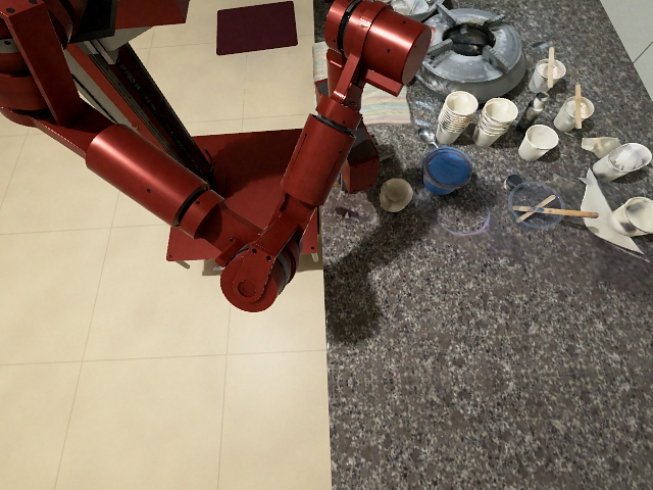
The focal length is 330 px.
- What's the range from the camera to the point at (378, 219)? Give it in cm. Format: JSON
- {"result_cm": 61.3}
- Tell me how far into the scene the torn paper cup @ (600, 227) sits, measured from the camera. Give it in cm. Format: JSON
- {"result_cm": 58.2}
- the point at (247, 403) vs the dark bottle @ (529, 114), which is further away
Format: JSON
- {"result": "point at (247, 403)"}
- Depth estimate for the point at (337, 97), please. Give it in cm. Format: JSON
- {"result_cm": 34.0}
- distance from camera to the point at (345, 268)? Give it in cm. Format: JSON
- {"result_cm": 58.2}
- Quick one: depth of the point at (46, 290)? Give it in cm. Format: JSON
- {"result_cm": 145.6}
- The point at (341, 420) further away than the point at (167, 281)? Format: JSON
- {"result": false}
